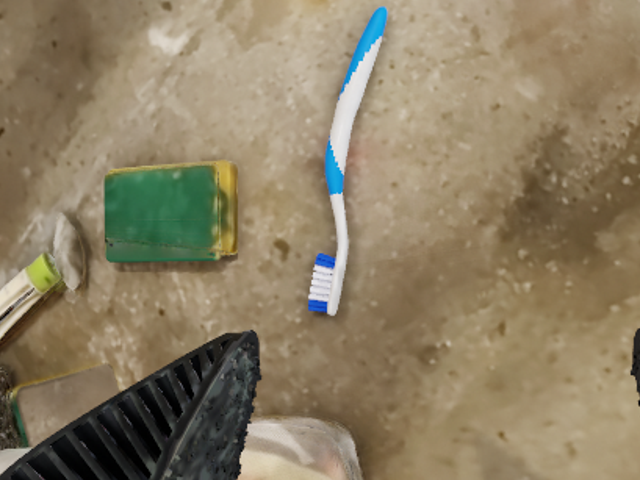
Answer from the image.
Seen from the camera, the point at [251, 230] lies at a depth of 0.319 m.
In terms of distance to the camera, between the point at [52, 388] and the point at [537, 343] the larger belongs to the point at [52, 388].
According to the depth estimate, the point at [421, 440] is 0.288 m from the camera.
